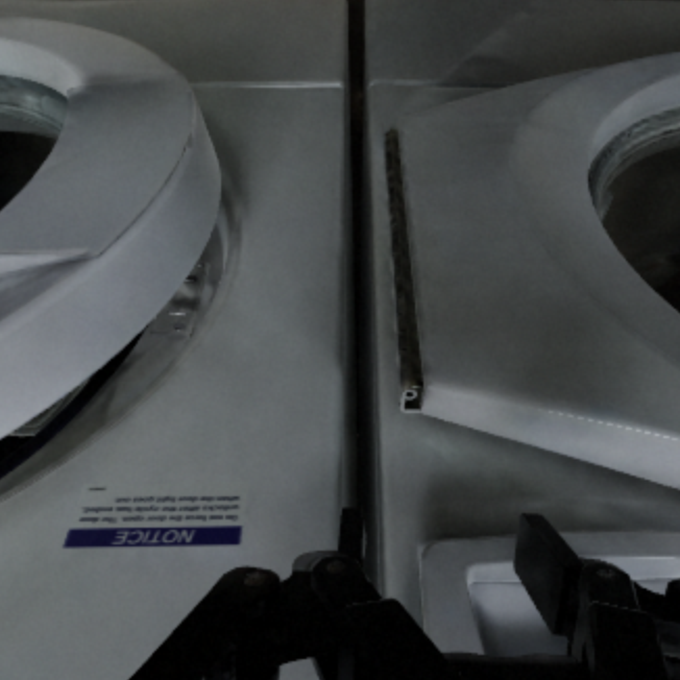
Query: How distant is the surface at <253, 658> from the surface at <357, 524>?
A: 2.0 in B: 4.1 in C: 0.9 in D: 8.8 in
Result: A: 2.0 in
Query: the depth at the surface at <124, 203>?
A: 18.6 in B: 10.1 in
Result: B: 10.1 in
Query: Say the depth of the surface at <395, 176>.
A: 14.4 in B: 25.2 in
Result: A: 14.4 in
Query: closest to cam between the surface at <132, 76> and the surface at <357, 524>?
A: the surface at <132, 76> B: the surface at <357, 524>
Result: B: the surface at <357, 524>
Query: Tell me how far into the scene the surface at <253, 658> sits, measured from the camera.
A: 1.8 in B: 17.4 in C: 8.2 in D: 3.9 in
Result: D: 3.9 in
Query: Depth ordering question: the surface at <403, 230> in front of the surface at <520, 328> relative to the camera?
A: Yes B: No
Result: B: No
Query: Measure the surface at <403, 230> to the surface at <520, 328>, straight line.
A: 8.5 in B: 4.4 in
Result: B: 4.4 in
